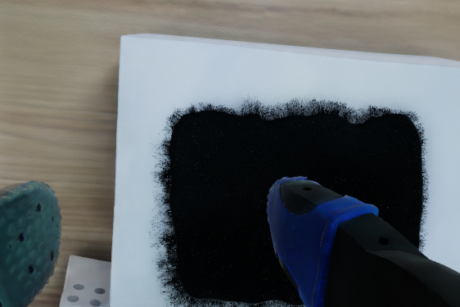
finger-to-black fur cloth at <387, 146> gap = 8.6 cm
fingertip distance (point <42, 0>) = 15.1 cm
in-plane offset from the tool axis to point <68, 277> = left by 5.5 cm and down by 9.7 cm
